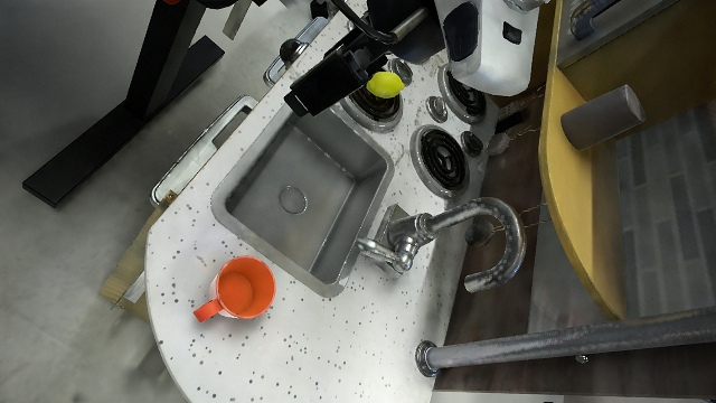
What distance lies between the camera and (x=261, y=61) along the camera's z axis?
50.35 inches

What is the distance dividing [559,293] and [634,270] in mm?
75

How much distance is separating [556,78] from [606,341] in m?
0.282

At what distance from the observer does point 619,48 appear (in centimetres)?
44.6

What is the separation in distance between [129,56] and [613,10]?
1036mm

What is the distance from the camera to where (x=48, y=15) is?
0.945 m

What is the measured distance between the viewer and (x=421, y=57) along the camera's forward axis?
31.6 cm

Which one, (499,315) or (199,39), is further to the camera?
(199,39)

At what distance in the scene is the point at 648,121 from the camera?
491 mm

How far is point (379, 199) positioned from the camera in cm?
58.1

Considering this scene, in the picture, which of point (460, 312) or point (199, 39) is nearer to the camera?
point (460, 312)

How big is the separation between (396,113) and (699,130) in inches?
14.96

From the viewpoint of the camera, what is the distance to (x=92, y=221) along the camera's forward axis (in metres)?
0.857

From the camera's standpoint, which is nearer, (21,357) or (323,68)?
(323,68)

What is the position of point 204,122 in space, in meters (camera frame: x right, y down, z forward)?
(-0.406, -0.208, 1.089)

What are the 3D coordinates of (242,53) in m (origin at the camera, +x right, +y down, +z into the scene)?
(-0.349, -0.447, 1.245)

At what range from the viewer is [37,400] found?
0.715 meters
